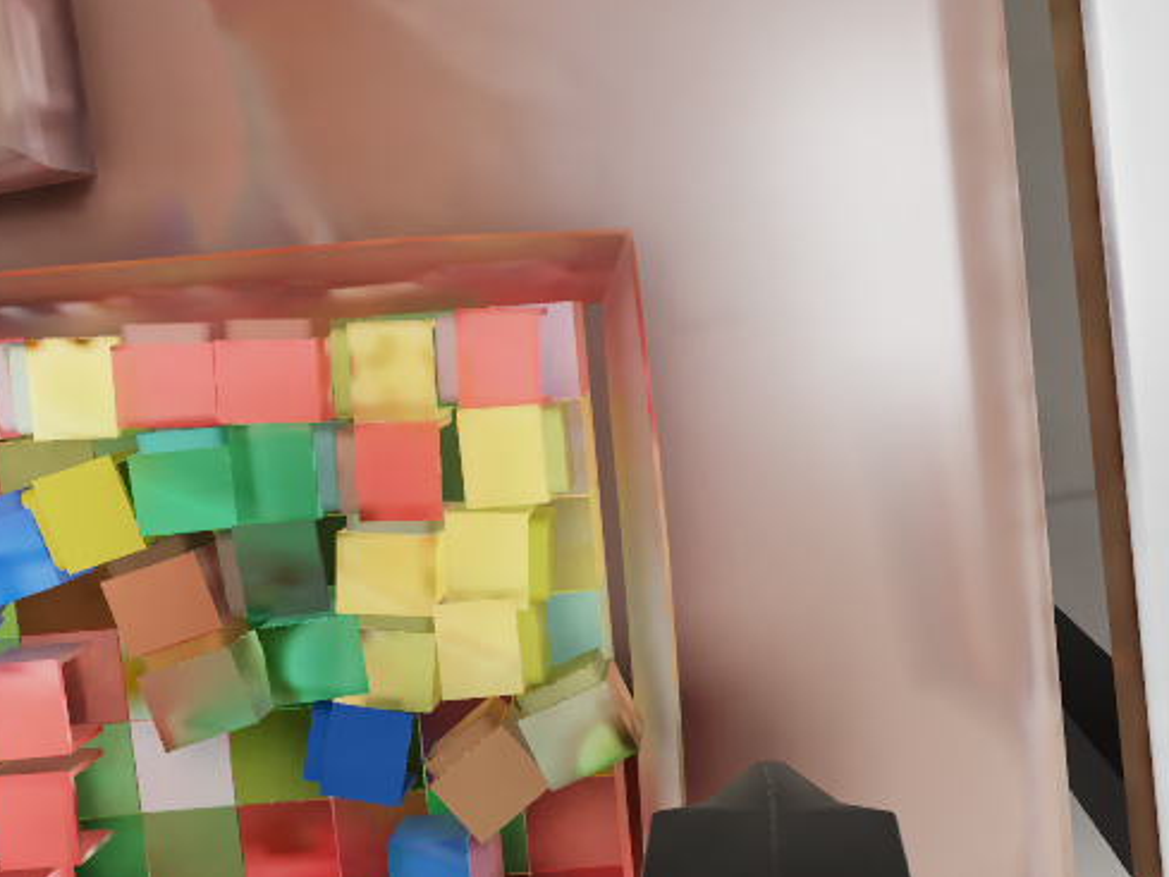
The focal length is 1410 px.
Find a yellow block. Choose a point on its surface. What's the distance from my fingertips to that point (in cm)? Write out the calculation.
Where the fingertips would meet: pixel (767, 764), depth: about 18.0 cm
Yellow block: pixel (512, 562), depth: about 21.5 cm
Ahead = object depth - fingertip depth = 21.5 - 18.0 = 3.5 cm
Right of the fingertips: about -3.8 cm
Down from the fingertips: about -2.3 cm
Straight-line distance = sqrt(ahead^2 + right^2 + down^2) = sqrt(3.5^2 + (-3.8)^2 + (-2.3)^2) = 5.7 cm
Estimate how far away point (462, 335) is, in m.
0.21
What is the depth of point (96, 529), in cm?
21.2
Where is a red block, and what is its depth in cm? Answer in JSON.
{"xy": [34, 813], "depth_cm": 21.7}
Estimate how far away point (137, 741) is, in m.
0.23
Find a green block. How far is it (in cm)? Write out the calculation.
Pixel: (168, 479)
Edges: (179, 427), (186, 532)
Size in pixels = sqrt((186 - 179)^2 + (532 - 427)^2) = 105 px
Actual size: about 1.6 cm
Distance = focal length * actual size / size in pixels = 1410 * 1.6 / 105 = 21.5 cm
